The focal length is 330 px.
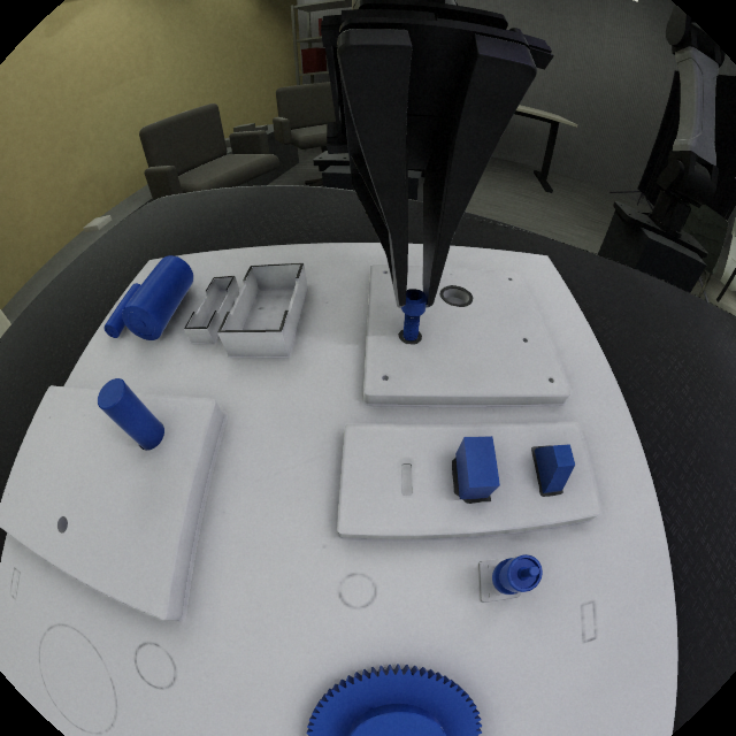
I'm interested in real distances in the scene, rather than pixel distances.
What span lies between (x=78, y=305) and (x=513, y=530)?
40.2 centimetres

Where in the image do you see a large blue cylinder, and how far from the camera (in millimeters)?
[146, 308], 173 millimeters

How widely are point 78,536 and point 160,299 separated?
15.2cm

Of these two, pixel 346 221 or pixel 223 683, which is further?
pixel 346 221

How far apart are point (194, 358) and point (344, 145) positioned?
150mm

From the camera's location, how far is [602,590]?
0.313 feet

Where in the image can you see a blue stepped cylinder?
(526, 572)

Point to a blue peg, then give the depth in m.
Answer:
(144,434), 0.122 m

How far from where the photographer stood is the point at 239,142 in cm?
144.4

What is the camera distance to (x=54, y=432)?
0.131 meters

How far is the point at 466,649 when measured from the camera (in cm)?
8.9

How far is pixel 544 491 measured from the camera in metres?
0.119

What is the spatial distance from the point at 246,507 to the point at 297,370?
0.255ft

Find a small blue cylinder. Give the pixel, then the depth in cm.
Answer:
(409, 311), 15.8 cm

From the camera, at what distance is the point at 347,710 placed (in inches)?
2.72

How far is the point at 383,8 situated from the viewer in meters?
0.059

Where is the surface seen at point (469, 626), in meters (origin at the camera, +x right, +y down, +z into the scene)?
(0.039, 0.100, 0.095)

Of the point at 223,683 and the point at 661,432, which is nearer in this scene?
the point at 223,683

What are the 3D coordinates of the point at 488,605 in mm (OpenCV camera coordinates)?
(47, 94, 100)

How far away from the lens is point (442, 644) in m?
0.091

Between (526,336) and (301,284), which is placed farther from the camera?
(301,284)
